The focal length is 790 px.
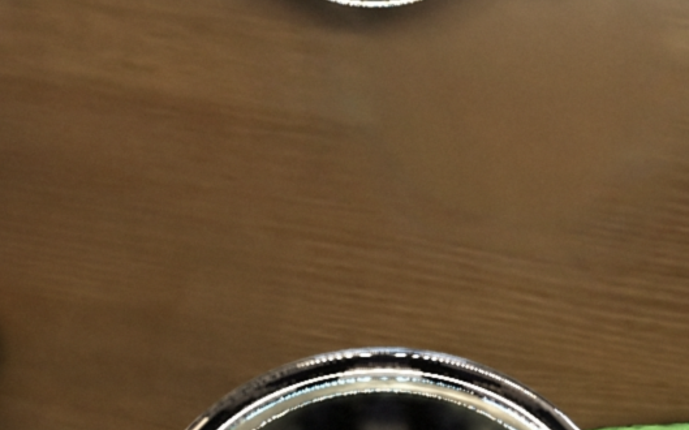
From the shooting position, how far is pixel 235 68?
0.261m

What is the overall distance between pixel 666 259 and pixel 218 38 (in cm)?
16.9

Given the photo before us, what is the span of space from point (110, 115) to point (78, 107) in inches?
0.41

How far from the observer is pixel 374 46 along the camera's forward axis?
258mm

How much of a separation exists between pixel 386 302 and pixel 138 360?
91 mm

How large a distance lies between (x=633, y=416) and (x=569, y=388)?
0.086ft

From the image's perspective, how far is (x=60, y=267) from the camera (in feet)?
0.915

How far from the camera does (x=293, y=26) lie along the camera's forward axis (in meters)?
0.258

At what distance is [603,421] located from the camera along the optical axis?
0.287m

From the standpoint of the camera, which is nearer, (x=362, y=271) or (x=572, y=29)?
(x=572, y=29)

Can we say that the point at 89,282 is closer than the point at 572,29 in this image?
No

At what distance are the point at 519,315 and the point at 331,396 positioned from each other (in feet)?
0.479

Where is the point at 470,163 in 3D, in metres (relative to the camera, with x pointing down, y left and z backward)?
(-0.017, -0.043, -0.266)

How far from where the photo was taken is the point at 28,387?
29.0cm

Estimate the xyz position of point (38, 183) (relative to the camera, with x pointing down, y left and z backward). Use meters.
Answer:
(-0.011, 0.103, -0.272)

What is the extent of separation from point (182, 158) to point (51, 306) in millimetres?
72

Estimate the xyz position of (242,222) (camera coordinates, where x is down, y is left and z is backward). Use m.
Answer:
(0.003, 0.035, -0.273)

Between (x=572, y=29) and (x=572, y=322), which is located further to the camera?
(x=572, y=322)

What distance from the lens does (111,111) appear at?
266 millimetres

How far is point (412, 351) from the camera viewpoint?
0.142m

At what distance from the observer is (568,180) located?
26.7cm
